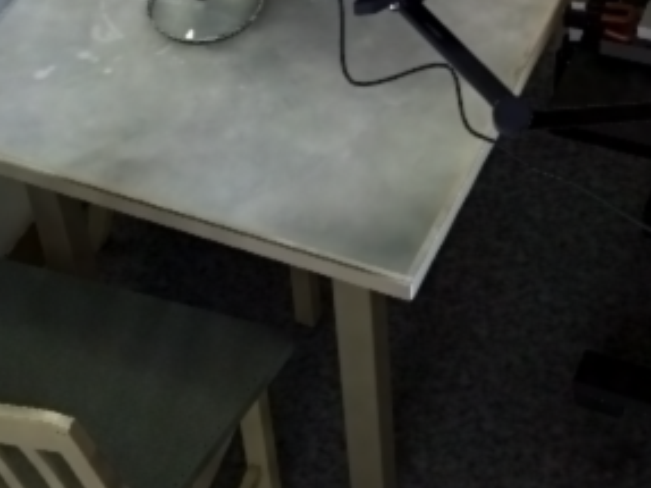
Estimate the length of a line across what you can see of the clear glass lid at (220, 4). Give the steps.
Actual span ≈ 17.0 cm
Opposite edges: (147, 4), (263, 4)
Apparent span = 263 − 147 = 116 px
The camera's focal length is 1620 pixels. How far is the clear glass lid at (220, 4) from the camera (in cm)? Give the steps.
Distance = focal length × actual span / apparent span = 1620 × 17.0 / 116 = 237.4 cm
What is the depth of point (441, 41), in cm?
185.5
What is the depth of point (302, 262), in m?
2.03
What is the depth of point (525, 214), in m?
2.98
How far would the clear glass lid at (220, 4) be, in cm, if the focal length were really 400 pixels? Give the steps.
Distance = focal length × actual span / apparent span = 400 × 17.0 / 116 = 58.6 cm
